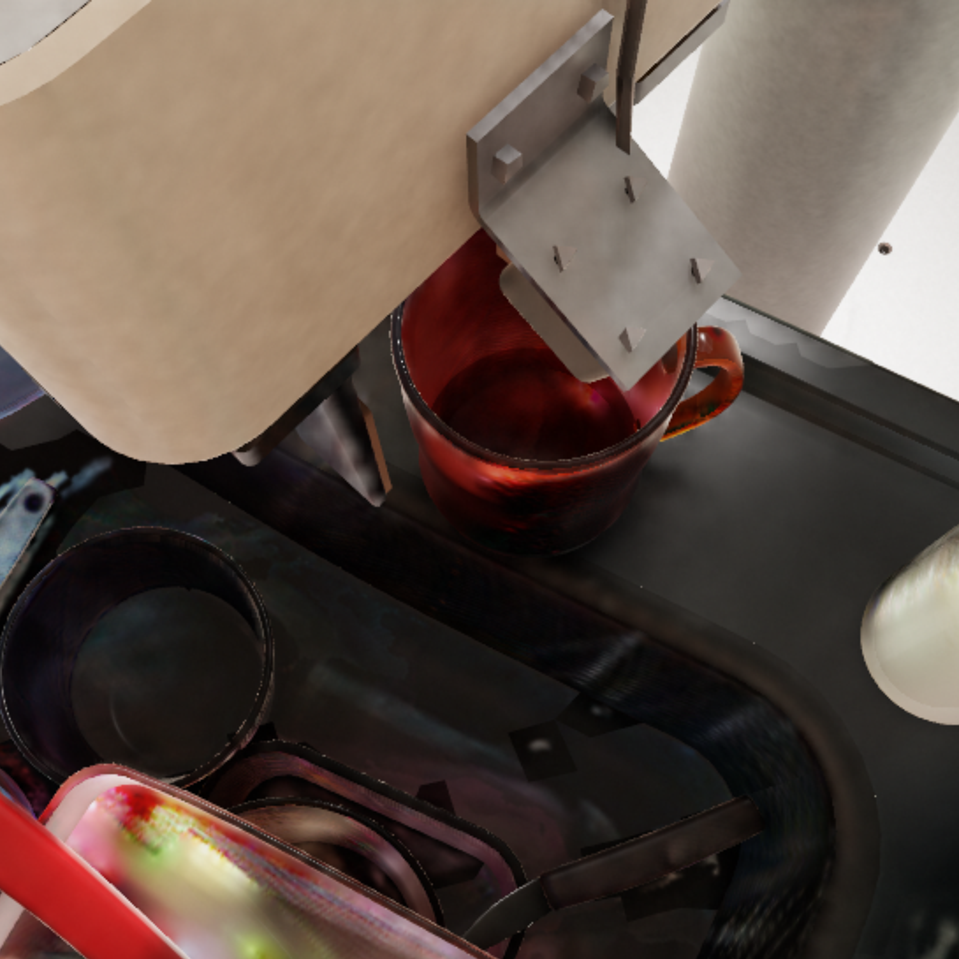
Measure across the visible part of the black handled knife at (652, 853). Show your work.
Actual size ≈ 12.3 cm
Opposite edges: (468, 930), (758, 810)
Size in pixels = √((758 - 468)² + (930 - 810)²) = 314 px
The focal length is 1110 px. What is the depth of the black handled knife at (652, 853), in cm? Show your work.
Distance = focal length · actual size / size in pixels = 1110 · 12.3 / 314 = 43.5 cm
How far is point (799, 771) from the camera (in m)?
0.407
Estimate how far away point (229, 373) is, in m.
0.146
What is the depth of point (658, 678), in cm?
43.4
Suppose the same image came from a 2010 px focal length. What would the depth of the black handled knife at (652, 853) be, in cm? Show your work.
Distance = focal length · actual size / size in pixels = 2010 · 12.3 / 314 = 78.7 cm
